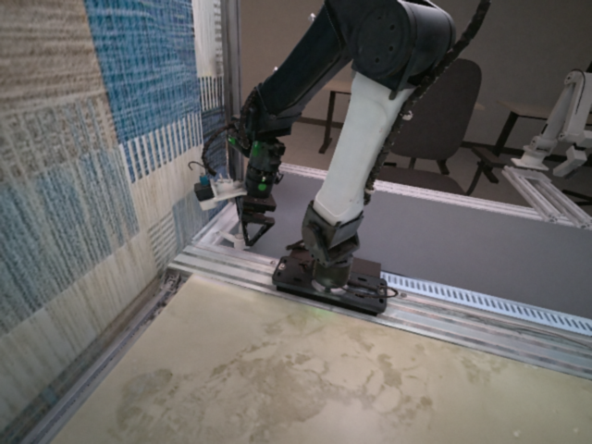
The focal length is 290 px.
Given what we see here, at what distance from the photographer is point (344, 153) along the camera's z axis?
1.184 ft

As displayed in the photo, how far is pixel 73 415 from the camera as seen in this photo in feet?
1.062

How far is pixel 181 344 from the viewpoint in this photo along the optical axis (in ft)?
1.336

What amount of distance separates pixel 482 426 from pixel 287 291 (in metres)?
0.320

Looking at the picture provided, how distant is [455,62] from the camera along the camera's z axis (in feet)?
5.155

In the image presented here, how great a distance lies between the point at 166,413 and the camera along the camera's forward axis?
333mm

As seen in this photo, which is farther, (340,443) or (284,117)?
(284,117)

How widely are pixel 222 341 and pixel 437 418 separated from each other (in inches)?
11.73

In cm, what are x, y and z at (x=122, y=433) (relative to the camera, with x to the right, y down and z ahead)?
(-19.1, 23.3, 31.4)

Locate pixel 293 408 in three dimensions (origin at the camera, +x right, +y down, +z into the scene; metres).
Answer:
(-0.003, 0.228, 0.349)

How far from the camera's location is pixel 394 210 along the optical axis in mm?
792

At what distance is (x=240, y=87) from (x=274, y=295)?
448 millimetres

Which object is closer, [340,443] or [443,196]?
[340,443]

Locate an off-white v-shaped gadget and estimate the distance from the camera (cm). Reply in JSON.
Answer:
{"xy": [233, 239], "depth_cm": 58.3}

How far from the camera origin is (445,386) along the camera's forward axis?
38.8cm

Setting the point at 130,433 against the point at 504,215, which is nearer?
the point at 130,433

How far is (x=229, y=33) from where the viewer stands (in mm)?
563

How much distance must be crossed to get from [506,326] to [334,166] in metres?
0.409
